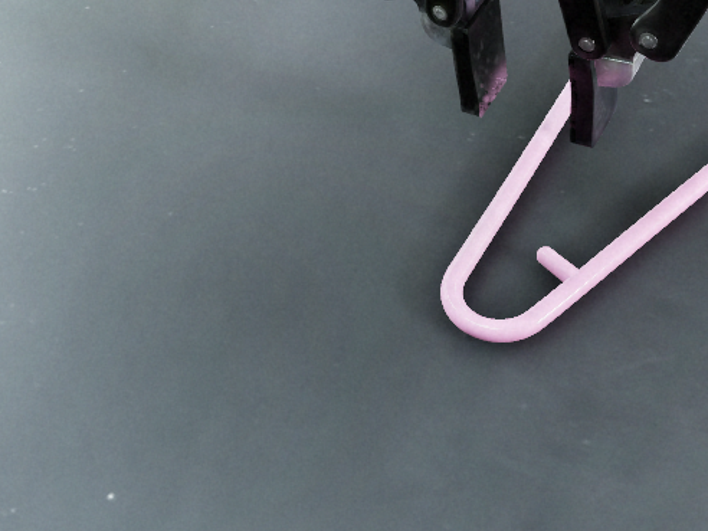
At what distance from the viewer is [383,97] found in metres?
0.390

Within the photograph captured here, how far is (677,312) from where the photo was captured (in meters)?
0.303

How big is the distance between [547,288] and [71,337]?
6.16 inches

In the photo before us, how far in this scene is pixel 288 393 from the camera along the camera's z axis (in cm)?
31.2

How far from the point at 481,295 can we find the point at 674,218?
0.068 meters

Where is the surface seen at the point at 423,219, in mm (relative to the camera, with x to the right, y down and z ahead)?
(24, -16, 346)

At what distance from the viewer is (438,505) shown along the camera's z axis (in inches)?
11.02

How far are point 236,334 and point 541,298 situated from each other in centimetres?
9.8

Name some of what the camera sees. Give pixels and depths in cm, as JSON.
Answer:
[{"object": "pink coat hanger", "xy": [665, 212], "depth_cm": 32.1}]

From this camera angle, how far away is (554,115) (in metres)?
0.357

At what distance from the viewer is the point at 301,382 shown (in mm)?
314

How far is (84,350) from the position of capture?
0.337 m

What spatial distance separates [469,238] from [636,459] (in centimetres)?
8.9

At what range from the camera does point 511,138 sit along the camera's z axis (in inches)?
14.29

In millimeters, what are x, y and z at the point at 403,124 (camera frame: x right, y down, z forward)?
(19, -53, 378)
